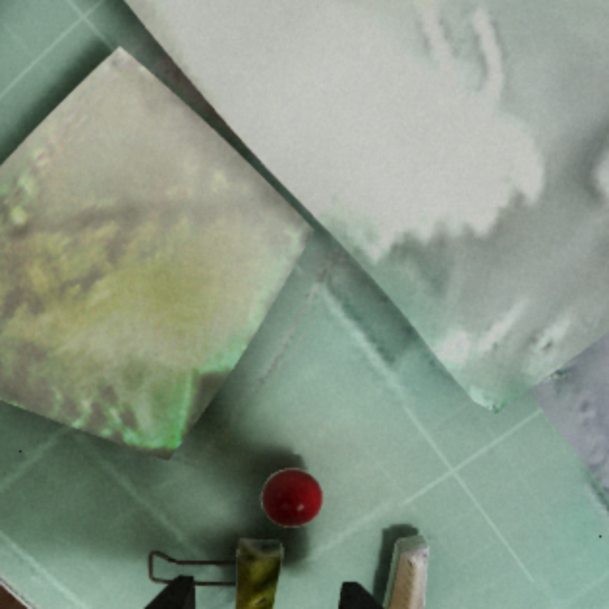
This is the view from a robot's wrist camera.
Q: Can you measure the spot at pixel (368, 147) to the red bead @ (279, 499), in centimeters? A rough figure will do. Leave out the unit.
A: 6
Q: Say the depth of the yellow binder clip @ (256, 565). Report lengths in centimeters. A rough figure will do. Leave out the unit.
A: 11
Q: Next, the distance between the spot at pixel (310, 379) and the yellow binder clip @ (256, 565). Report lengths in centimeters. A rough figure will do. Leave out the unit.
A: 4
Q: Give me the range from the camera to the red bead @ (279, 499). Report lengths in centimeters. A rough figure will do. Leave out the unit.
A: 10
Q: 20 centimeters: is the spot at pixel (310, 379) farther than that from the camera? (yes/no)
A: no
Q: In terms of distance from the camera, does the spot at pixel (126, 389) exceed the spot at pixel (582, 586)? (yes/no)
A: no
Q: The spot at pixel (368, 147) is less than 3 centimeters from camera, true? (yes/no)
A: no
